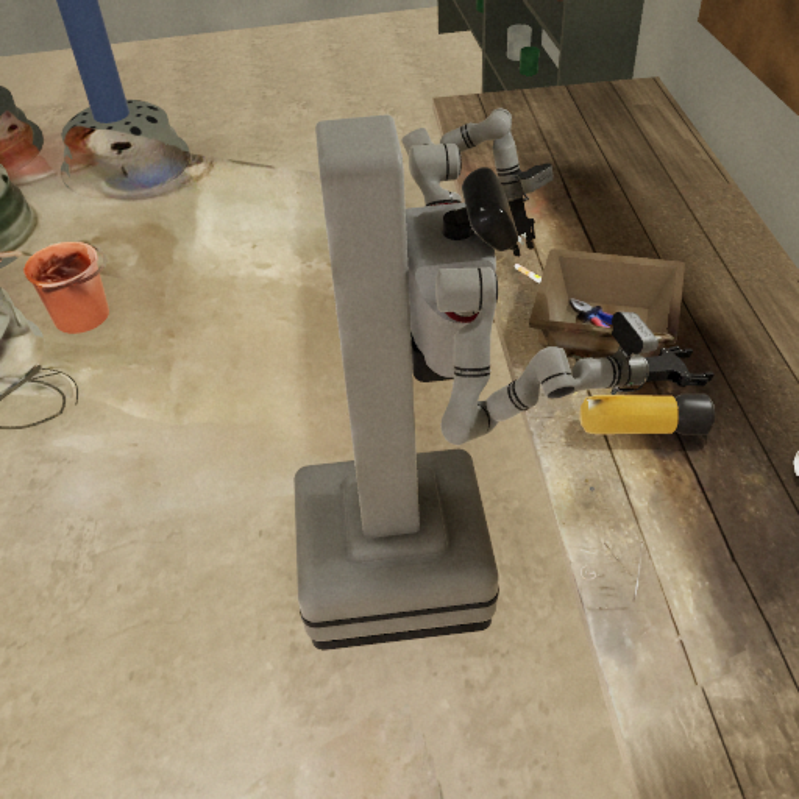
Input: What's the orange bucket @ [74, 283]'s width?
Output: 0.29 meters
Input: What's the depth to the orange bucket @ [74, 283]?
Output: 3.40 meters
